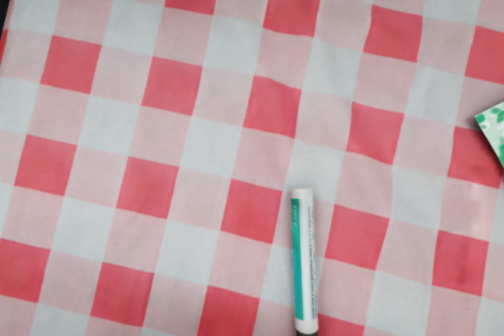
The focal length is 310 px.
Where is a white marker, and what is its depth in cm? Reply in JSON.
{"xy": [309, 276], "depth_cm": 21.8}
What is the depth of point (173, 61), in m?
0.246
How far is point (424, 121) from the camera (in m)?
0.241
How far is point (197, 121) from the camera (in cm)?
24.4
